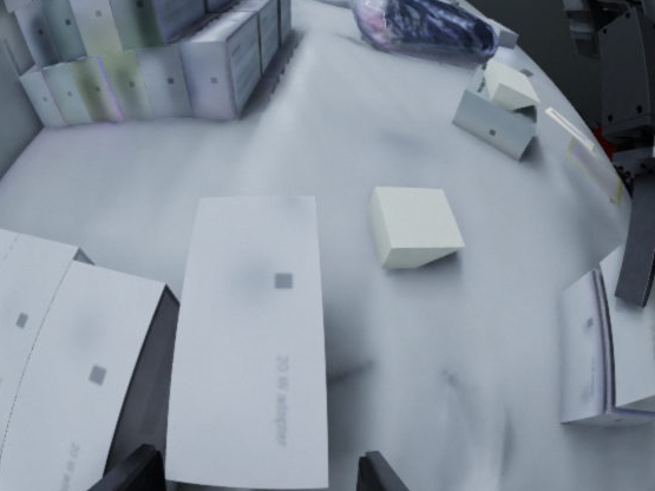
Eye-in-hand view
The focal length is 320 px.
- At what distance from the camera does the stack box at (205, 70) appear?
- 0.228 m
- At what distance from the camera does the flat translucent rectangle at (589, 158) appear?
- 0.344 m
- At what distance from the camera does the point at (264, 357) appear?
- 0.083 m
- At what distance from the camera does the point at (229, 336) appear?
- 0.085 m
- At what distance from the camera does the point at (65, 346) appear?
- 0.074 m
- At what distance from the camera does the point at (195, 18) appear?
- 0.242 m
